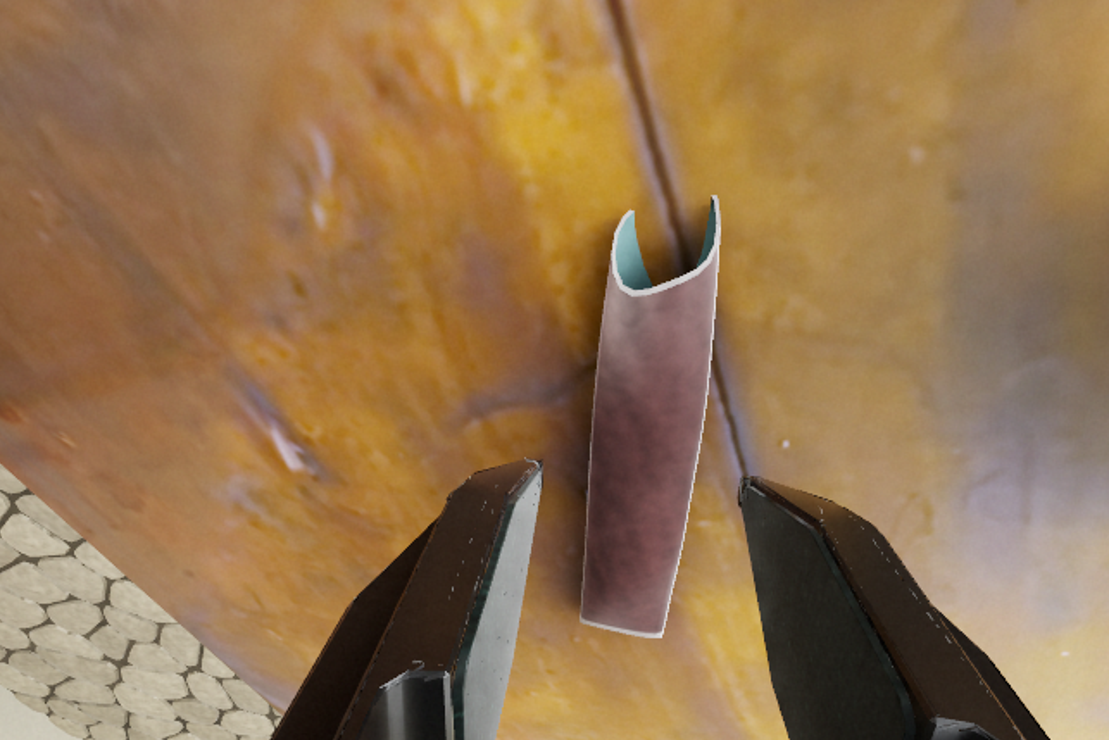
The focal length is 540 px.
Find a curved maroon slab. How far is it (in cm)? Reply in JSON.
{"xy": [647, 518], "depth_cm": 11.4}
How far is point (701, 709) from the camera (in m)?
0.165
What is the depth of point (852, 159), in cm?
8.3
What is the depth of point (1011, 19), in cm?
7.2
